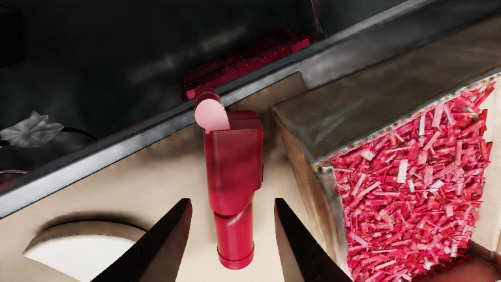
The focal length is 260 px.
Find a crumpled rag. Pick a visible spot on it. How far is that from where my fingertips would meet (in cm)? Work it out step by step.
Where the fingertips would meet: at (232, 202), depth ≈ 13.4 cm
Crumpled rag: at (27, 136), depth ≈ 32.1 cm
Ahead = object depth - fingertip depth = 32.1 - 13.4 = 18.7 cm
Right of the fingertips ≈ -26.6 cm
Down from the fingertips ≈ -3.7 cm
Straight-line distance = √(ahead² + right² + down²) = √(18.7² + (-26.6)² + (-3.7)²) = 32.7 cm
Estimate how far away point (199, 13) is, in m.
0.83
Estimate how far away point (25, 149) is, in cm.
91.6
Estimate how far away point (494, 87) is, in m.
0.18
